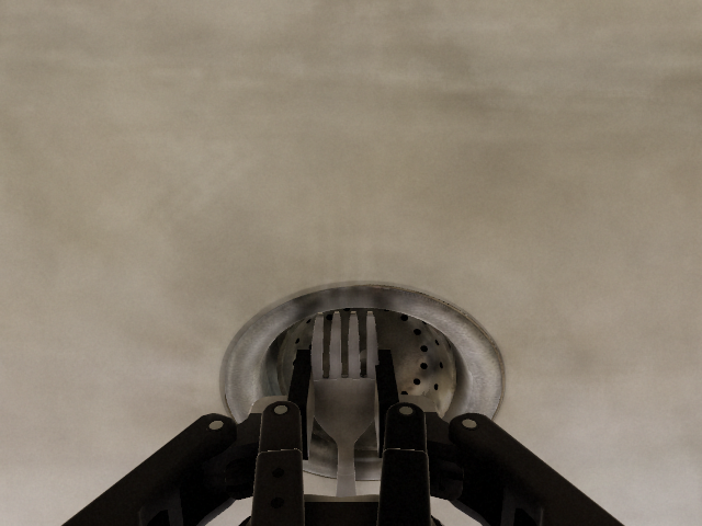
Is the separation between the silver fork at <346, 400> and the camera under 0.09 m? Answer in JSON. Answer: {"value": false}
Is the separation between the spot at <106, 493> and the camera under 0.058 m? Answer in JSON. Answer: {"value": false}
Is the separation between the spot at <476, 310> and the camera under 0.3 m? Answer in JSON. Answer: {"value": true}
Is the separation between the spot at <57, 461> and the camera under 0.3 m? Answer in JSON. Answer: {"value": true}
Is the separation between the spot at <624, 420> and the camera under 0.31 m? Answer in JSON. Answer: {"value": true}
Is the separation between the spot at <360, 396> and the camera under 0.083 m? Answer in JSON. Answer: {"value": false}
